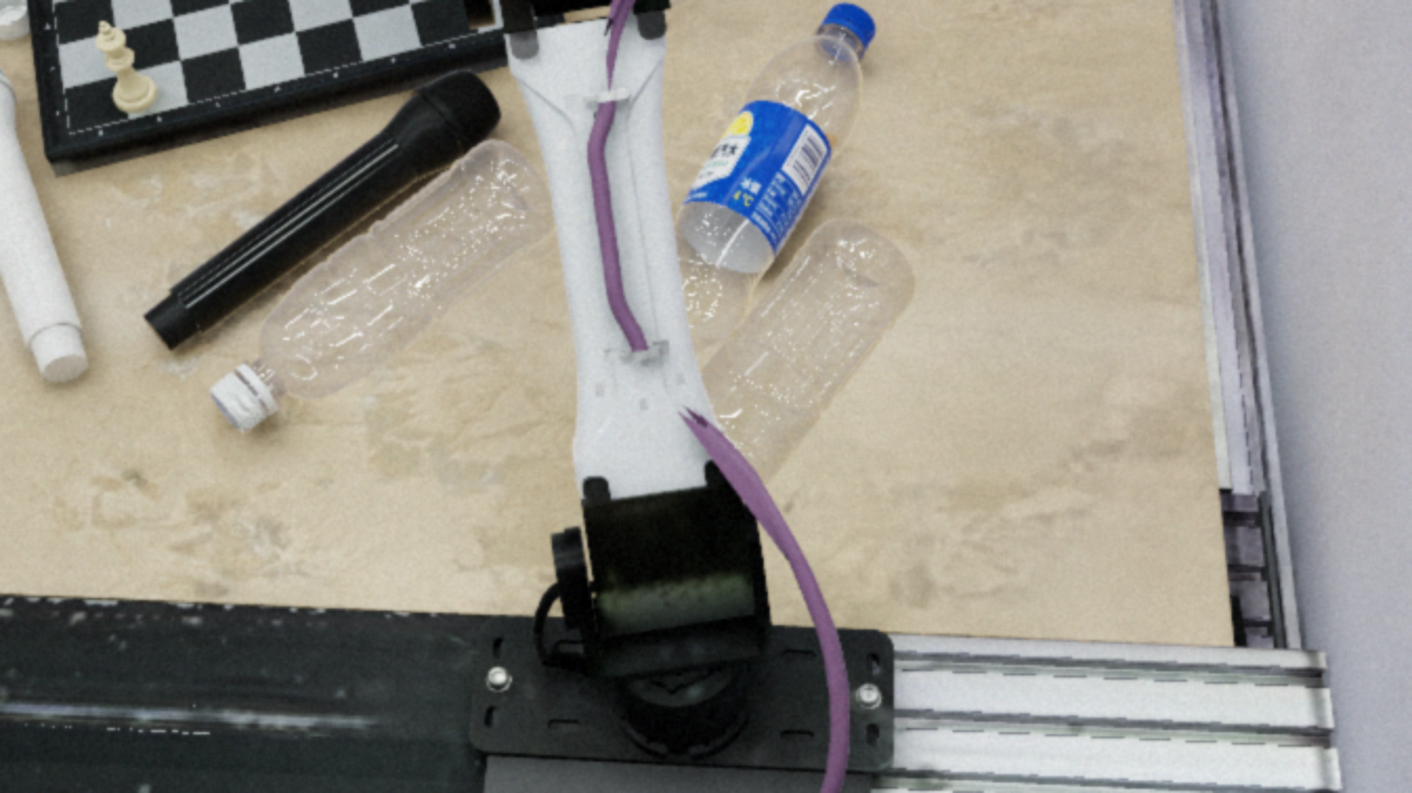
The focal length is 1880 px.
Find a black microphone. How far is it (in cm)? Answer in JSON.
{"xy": [466, 114], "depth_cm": 106.3}
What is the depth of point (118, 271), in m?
1.08
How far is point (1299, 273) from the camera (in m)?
0.97
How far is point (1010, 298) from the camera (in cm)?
101.9
